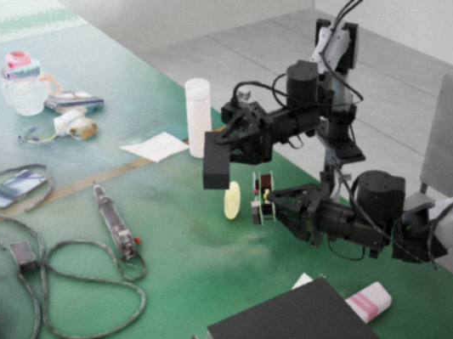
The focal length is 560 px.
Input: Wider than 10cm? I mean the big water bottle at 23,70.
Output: Yes
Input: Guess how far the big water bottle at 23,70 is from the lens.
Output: Roughly 161cm
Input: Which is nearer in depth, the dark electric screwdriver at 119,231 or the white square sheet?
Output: The dark electric screwdriver
